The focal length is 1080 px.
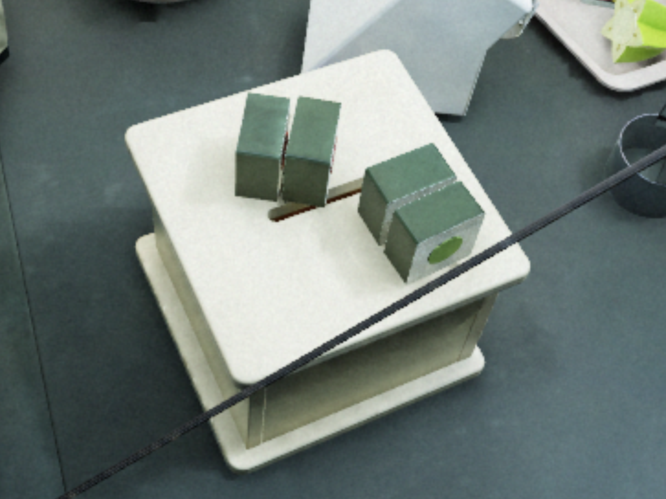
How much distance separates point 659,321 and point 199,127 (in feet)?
0.95

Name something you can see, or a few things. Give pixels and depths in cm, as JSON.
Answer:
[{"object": "green half star fruit", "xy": [661, 26], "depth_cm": 70.8}, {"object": "cucumber sushi slice", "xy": [415, 241], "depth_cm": 46.5}, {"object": "dark green sushi roll", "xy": [265, 110], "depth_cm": 49.5}]

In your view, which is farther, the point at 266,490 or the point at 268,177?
the point at 266,490

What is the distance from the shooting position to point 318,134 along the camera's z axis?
490mm

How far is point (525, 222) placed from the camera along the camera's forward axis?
2.147 ft

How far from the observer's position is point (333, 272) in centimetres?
49.6

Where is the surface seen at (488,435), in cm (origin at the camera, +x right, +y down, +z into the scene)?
(8.3, 9.9, 58.1)

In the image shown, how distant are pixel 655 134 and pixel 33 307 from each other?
0.39m

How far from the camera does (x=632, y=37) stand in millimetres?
703

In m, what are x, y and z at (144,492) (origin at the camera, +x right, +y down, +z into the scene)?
(-0.095, 0.122, 0.549)

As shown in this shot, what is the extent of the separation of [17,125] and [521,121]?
317 mm

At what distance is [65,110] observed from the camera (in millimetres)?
670

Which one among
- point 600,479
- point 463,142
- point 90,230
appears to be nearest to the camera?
point 600,479

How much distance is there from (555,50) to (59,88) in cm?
32.9

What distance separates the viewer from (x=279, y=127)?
0.49 meters

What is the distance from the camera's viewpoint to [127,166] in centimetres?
65.2

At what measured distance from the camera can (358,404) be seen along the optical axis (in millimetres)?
572

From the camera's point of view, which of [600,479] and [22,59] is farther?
[22,59]
